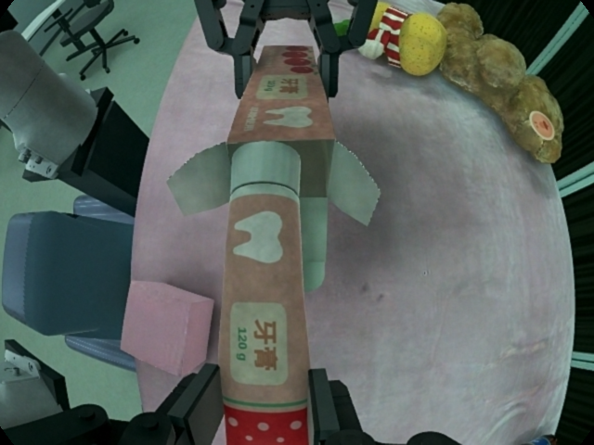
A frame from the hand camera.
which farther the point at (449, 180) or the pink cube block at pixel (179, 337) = The point at (449, 180)
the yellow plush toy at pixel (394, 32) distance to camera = 252 mm
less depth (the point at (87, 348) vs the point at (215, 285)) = The point at (215, 285)
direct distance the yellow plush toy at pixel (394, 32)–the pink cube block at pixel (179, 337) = 434 mm
